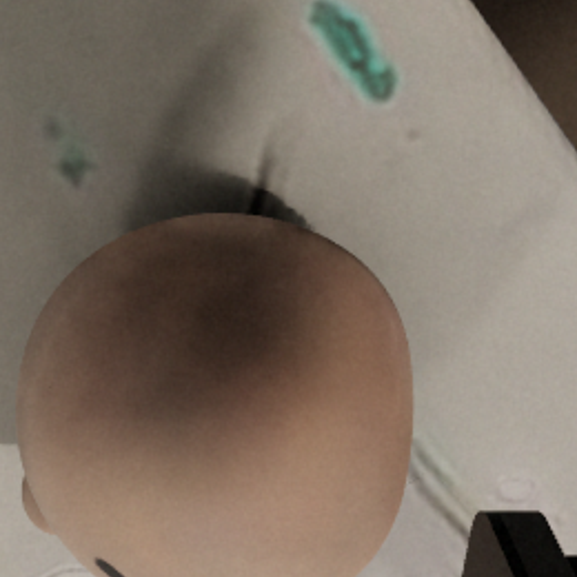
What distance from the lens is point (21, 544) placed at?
0.990ft

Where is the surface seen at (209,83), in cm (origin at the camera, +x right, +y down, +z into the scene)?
(-1.8, -4.6, 25.6)

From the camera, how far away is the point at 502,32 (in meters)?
1.02

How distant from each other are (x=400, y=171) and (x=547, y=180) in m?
0.04

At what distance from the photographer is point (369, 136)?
265 millimetres

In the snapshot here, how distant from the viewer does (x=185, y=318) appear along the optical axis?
8.17 inches

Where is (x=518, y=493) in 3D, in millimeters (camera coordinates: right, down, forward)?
(64, 58, 312)

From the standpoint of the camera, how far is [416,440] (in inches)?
11.85

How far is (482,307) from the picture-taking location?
287mm

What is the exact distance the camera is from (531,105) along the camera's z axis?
0.876 ft

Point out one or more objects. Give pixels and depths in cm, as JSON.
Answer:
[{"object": "round toy", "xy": [243, 356], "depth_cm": 20.5}]

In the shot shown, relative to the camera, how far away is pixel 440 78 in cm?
26.2
